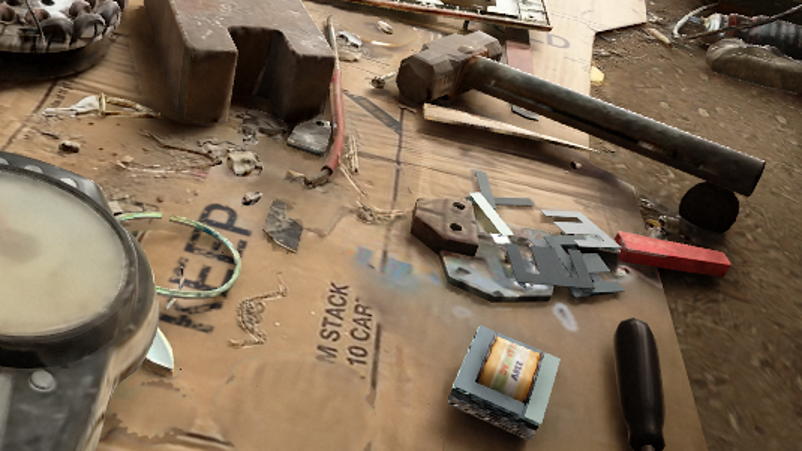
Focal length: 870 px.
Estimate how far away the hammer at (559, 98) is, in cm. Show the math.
Real size ≈ 23.4 cm
Opposite edges: (409, 56), (719, 143)
Apparent size = √((719 - 409)² + (143 - 56)²) = 322 px
Distance from the camera = focal length × real size / apparent size = 870 × 23.4 / 322 = 63.2 cm
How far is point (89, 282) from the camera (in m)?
0.36
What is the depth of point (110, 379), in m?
0.34
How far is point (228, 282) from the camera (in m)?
0.46
